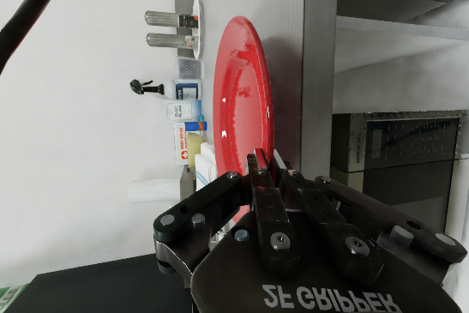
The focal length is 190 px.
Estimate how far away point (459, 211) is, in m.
0.350
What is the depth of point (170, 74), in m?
0.918
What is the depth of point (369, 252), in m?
0.062
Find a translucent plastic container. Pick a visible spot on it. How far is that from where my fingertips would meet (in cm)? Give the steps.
Where the fingertips would meet: pixel (264, 159), depth ~ 16.5 cm
Translucent plastic container: pixel (184, 75), depth ~ 73.3 cm
Forward = object depth - fingertip depth = 73.3 - 16.5 = 56.8 cm
Right of the fingertips ~ -17.7 cm
Down from the fingertips ~ -26.8 cm
Total distance = sqrt(forward**2 + right**2 + down**2) = sqrt(56.8**2 + (-17.7)**2 + (-26.8)**2) = 65.3 cm
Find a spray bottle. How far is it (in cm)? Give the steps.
Location: (180, 90)
Opposite edges: (131, 89), (202, 89)
Apparent span = 202 - 131 = 71 px
Actual span ~ 30.5 cm
Depth = focal length * actual span / apparent span = 190 * 30.5 / 71 = 81.6 cm
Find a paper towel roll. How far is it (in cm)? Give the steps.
Location: (144, 187)
Opposite edges: (154, 179), (155, 201)
Apparent span = sqrt((155 - 154)**2 + (201 - 179)**2) = 22 px
Actual span ~ 9.9 cm
Depth = focal length * actual span / apparent span = 190 * 9.9 / 22 = 85.5 cm
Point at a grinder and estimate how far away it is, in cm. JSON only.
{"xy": [172, 39], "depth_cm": 76.8}
